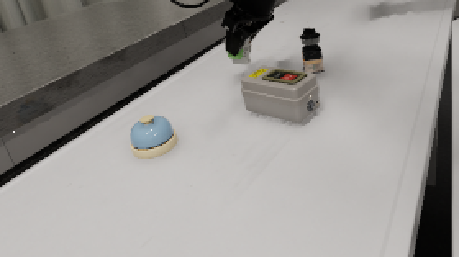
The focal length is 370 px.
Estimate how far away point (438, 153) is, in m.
1.54
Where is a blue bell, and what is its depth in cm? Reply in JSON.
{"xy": [148, 143], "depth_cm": 45.7}
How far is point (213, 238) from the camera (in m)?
0.33
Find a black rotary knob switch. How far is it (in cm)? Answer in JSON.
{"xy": [309, 49], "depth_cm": 59.4}
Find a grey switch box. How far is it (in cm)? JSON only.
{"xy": [304, 87], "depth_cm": 46.2}
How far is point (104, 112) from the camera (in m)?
0.63
